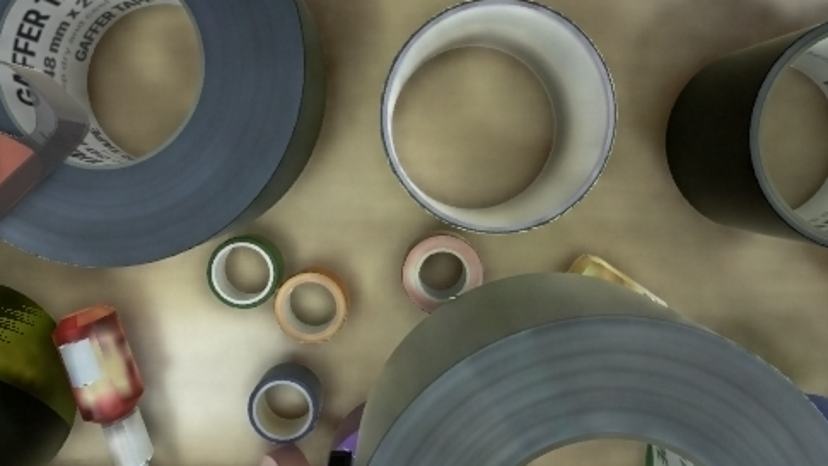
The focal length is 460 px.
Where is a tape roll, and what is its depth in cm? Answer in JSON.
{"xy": [543, 200], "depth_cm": 18.4}
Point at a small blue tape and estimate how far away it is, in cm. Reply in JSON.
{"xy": [277, 432], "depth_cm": 21.6}
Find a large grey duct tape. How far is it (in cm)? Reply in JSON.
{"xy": [472, 367], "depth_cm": 11.6}
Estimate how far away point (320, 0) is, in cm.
22.0
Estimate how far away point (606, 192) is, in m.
0.222
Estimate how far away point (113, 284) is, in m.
0.228
